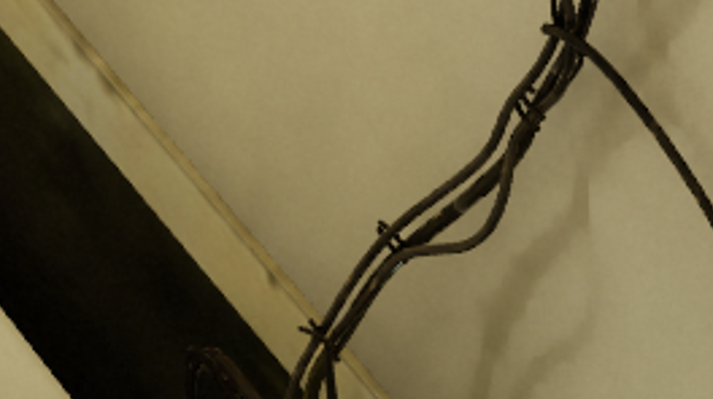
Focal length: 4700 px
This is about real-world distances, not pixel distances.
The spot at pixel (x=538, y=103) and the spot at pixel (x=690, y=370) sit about 0.10 metres from each other.
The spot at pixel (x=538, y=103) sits 1.47 metres from the camera.
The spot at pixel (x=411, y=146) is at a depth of 1.60 metres.
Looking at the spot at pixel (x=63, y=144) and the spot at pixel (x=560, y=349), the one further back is the spot at pixel (x=63, y=144).
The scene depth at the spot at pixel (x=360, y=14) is 1.59 metres.
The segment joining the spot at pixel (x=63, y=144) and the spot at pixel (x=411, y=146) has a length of 0.28 metres.
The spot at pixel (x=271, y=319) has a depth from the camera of 1.74 metres.
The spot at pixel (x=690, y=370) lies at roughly 1.49 metres from the camera.
